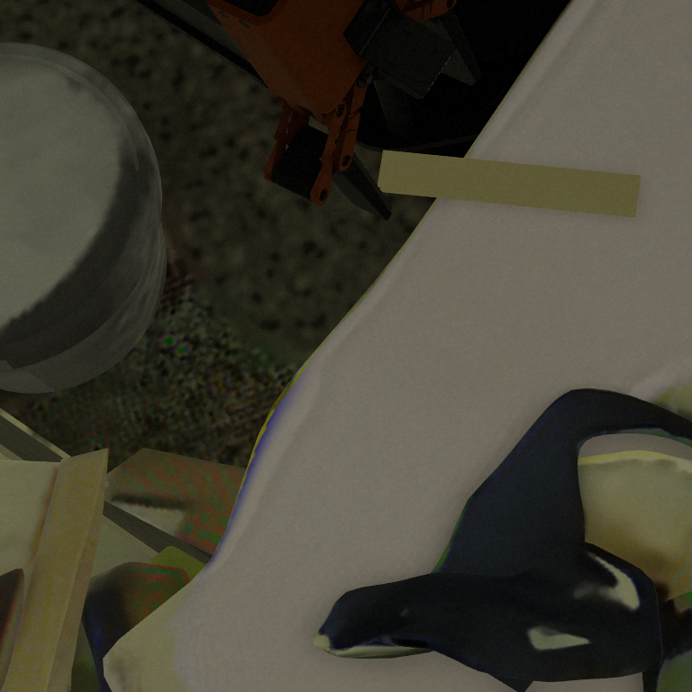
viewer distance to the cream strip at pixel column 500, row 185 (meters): 1.4
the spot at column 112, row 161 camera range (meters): 2.1
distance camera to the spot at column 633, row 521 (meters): 1.4
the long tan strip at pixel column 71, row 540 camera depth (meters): 1.7
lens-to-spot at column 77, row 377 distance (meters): 2.2
